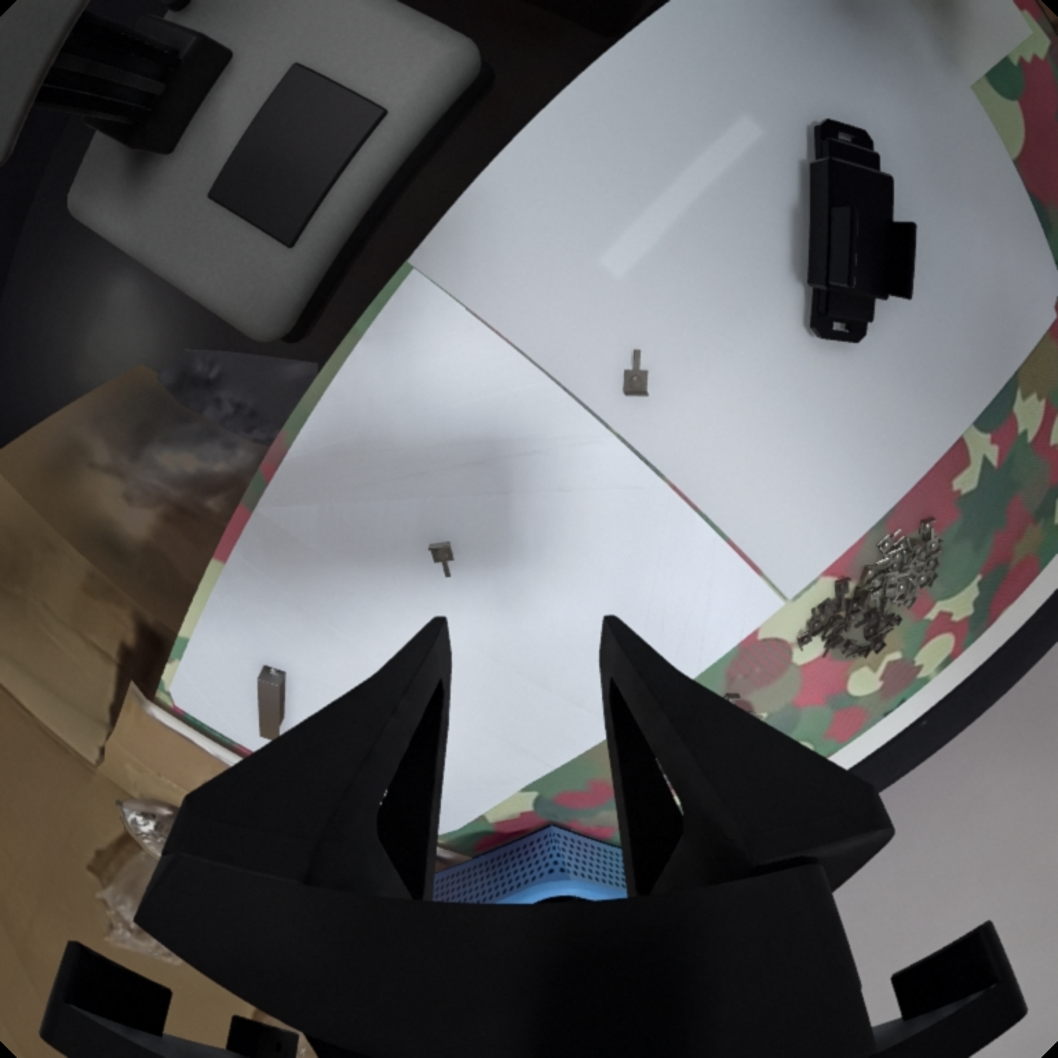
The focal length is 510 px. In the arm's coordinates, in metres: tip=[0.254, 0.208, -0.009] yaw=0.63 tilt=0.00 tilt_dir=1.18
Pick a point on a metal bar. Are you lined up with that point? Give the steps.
Metal bar: at (270, 675)
Going straight down, the gripper lands at: (521, 498)
Offset right in the image ≈ -0.123 m
Offset up in the image ≈ -0.089 m
Image right, in the arm's axes = (cos(yaw), sin(yaw)) = (cos(0.63), sin(0.63)) = (0.808, 0.589)
Image up, in the arm's axes = (-sin(yaw), cos(yaw)) = (-0.589, 0.808)
Move = offset right * image right + offset up * image up = -0.123 * (0.808, 0.589) + (-0.089) * (-0.589, 0.808) = (-0.047, -0.144) m
New position = tip + move = (0.254, 0.208) + (-0.047, -0.144) = (0.207, 0.064) m
Length of the move = sqrt((-0.047)^2 + (-0.144)^2) = 0.151 m
Lined up (within 0.02 m)? 0.151 >= 0.02, so no
